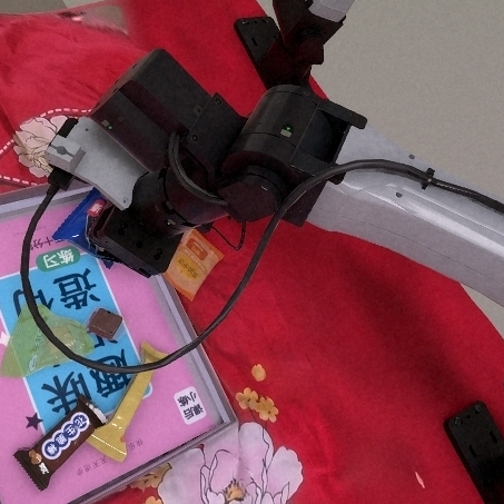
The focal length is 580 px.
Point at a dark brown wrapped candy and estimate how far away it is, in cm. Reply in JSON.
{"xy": [105, 326], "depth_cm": 58.7}
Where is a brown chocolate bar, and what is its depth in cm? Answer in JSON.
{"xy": [41, 468], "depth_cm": 51.5}
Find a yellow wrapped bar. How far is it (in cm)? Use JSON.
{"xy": [137, 386], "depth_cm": 56.6}
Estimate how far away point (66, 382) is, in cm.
56.9
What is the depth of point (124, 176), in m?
0.474
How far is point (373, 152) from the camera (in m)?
0.364
